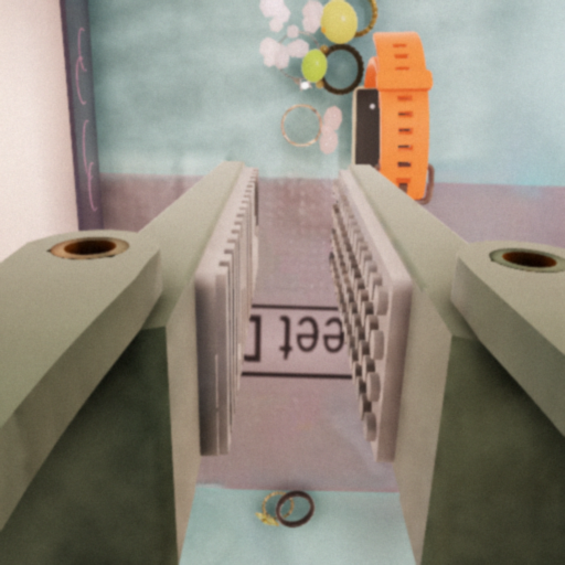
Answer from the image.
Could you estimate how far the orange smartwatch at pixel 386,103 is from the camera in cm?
20.0
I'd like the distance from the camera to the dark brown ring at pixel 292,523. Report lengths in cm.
33.0
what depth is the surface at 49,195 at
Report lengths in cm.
26.9
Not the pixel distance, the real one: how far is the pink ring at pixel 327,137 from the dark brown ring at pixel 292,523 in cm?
21.5
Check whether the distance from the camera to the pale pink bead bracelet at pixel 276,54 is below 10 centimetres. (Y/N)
N
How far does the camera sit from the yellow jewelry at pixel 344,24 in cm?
23.3
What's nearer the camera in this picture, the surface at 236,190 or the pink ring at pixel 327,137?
surface at 236,190
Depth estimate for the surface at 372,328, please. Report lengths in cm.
6.4
